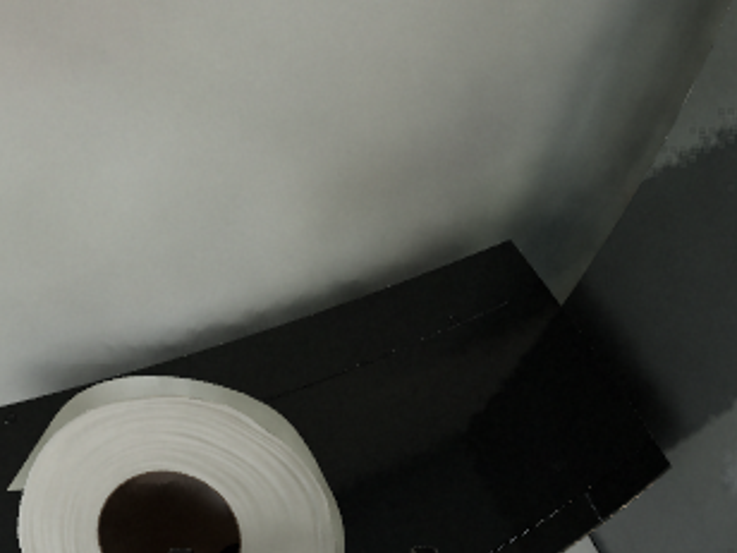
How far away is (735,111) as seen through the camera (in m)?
0.360

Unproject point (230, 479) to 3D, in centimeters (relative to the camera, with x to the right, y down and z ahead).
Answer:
(-4.0, 6.3, 15.6)

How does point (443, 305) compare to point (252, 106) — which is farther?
point (443, 305)

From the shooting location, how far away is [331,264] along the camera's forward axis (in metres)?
0.572

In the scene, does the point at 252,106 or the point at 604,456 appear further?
the point at 604,456

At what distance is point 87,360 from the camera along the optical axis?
0.509 m

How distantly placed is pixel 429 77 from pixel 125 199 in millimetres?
260

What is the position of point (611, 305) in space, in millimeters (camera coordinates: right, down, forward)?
(270, 39, 572)

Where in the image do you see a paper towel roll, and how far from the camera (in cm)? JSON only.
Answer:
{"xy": [125, 439], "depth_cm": 15.8}

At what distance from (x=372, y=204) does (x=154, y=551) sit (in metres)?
0.383

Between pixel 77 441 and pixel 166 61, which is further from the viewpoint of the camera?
pixel 166 61

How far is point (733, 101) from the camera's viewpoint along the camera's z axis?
359 millimetres

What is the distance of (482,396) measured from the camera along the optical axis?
49.4 cm

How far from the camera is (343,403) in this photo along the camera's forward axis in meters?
0.475

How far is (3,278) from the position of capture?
0.371 m

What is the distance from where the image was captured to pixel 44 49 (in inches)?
9.95

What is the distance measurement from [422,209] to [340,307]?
13.6cm

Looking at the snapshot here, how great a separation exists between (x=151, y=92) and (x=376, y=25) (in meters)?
0.164
